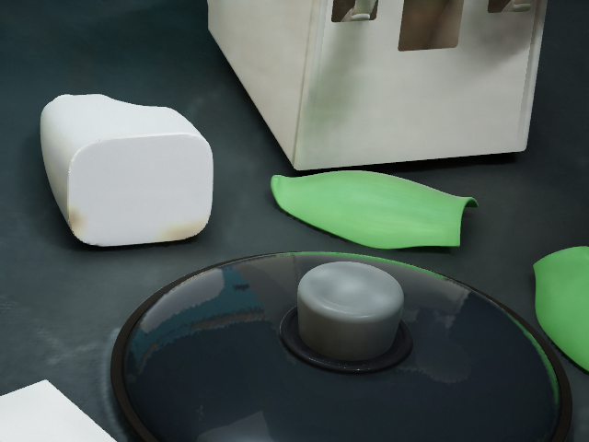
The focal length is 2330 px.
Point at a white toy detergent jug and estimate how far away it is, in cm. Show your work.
Position in the image: (121, 193)
Edges: (46, 169), (213, 169)
Size in the image = 213 - 46 = 167 px
True size: about 4.8 cm
Distance = focal length * true size / size in the image = 2330 * 4.8 / 167 = 67.0 cm
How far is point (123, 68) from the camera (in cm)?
73.5
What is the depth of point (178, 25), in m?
0.764
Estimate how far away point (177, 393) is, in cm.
57.1
